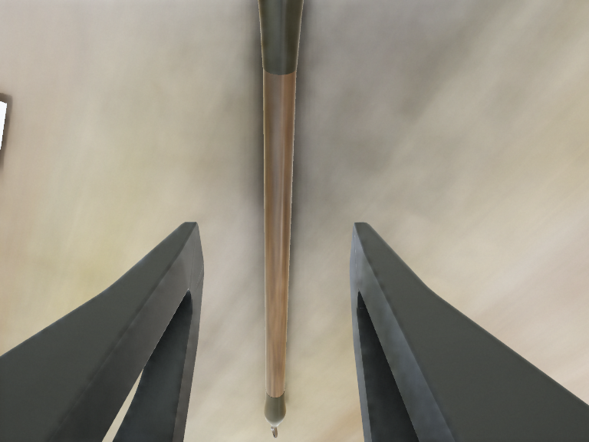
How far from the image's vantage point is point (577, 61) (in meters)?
0.131

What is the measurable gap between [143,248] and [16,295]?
55mm

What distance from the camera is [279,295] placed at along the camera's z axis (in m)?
0.177

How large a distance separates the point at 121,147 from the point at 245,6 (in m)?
0.053

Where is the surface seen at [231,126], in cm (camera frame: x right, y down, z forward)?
(-1.7, -2.5, 14.2)

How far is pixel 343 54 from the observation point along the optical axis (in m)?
0.128

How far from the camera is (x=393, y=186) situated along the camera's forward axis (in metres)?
0.158

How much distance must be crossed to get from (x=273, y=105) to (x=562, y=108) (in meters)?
0.078

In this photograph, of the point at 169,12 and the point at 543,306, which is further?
the point at 543,306

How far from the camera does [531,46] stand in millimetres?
128

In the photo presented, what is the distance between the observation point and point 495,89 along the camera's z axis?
0.136 m

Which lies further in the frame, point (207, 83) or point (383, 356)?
point (207, 83)

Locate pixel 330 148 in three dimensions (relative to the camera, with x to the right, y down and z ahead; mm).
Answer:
(10, -20, 148)

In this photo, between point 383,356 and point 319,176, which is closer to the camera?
point 383,356

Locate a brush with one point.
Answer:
(281, 59)

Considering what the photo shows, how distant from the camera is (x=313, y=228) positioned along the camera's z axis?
16.9 centimetres

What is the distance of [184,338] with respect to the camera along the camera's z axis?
10.2cm

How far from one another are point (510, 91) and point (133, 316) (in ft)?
0.365
